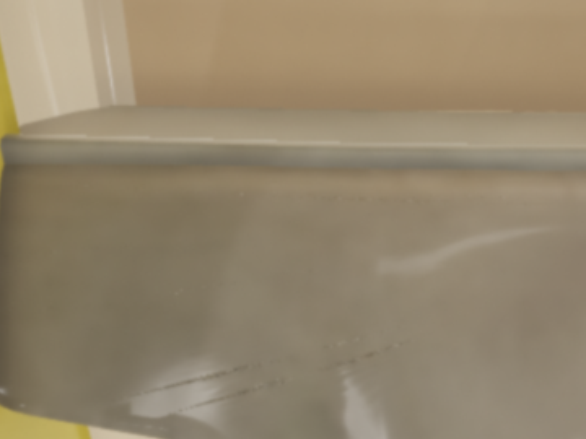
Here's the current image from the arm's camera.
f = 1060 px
The distance from the camera to the spot at pixel (526, 249) is ten centimetres.
From the viewpoint of this photo, the spot at pixel (432, 295) is ten centimetres away.
Going straight from the spot at pixel (505, 397) to the spot at pixel (371, 169) covers three centimetres.
The distance from the camera to the spot at pixel (547, 288) is ten centimetres.
Along the camera's viewing axis, the spot at pixel (371, 169) is eleven centimetres out.
From the spot at pixel (547, 288) to the spot at pixel (350, 415) it is two centimetres.
In camera coordinates, the spot at pixel (350, 415) has a depth of ten centimetres.
As far as I can tell, the spot at pixel (394, 317) is ten centimetres from the camera.
